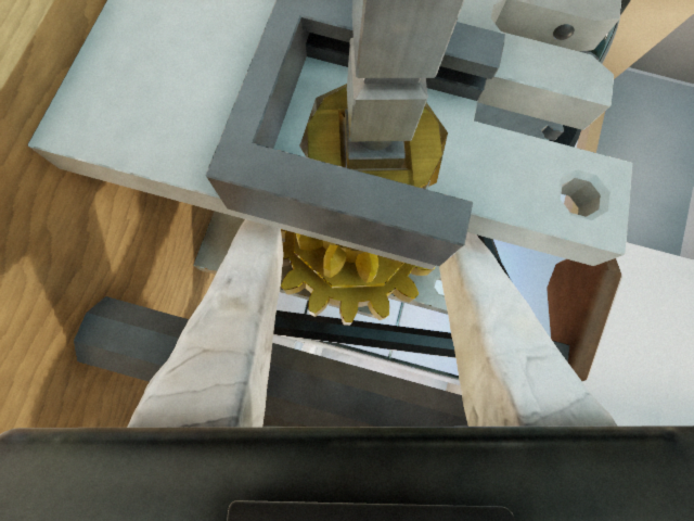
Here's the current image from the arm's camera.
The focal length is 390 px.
Looking through the camera, the point at (53, 215) is about 9.0 centimetres away.
Looking through the camera, the point at (5, 292) is about 8.3 centimetres away.
A string stretched from the point at (5, 292) to the shaft at (378, 78) would measure 8.9 centimetres.
As the crow flies, the point at (53, 215) to the point at (156, 297) is 6.5 centimetres.
